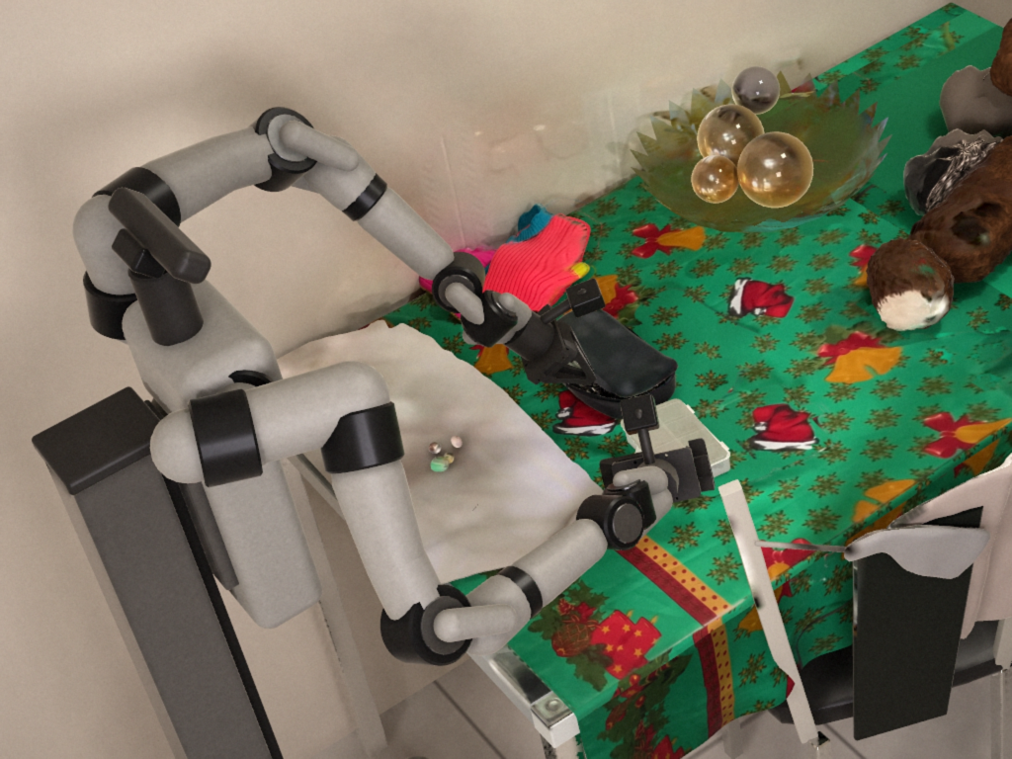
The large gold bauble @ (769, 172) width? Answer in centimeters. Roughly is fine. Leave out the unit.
11
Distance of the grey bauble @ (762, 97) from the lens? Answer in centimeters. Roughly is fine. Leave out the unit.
306
